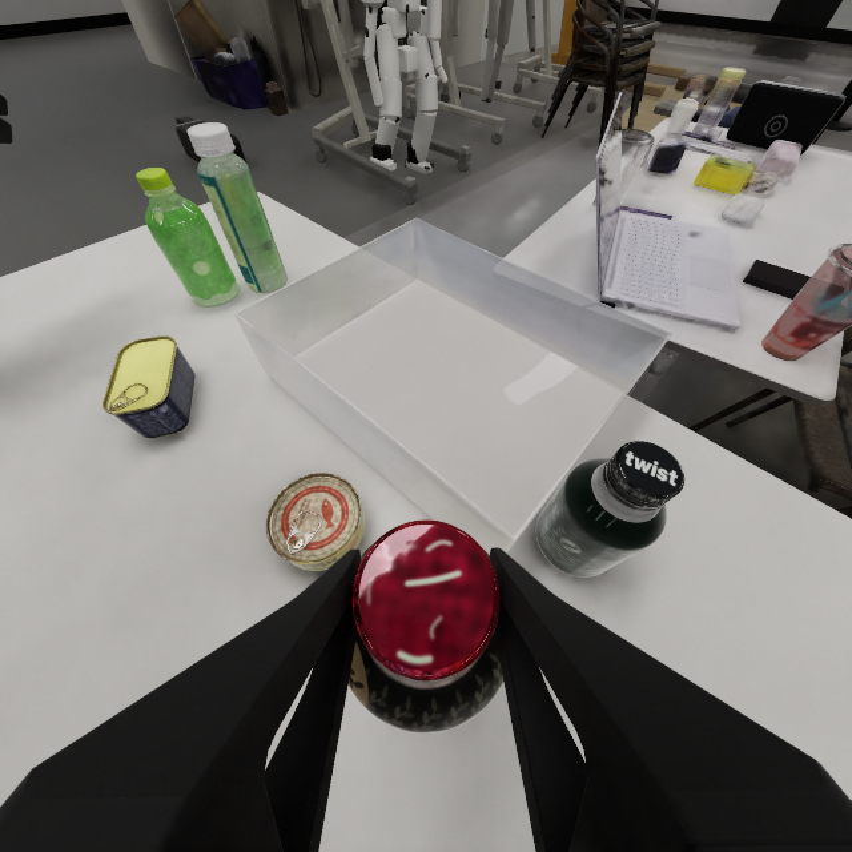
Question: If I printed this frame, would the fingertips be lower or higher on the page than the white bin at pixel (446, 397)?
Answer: Lower

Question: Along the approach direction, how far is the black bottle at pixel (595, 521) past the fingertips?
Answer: About 0.10 m

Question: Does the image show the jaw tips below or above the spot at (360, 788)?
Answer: Above

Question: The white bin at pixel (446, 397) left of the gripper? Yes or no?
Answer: No

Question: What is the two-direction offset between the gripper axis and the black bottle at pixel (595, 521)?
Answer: 0.11 m right; 0.05 m down

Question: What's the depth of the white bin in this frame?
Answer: About 0.40 m

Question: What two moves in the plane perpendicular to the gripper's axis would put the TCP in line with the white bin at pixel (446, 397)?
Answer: 0.02 m right; 0.03 m down

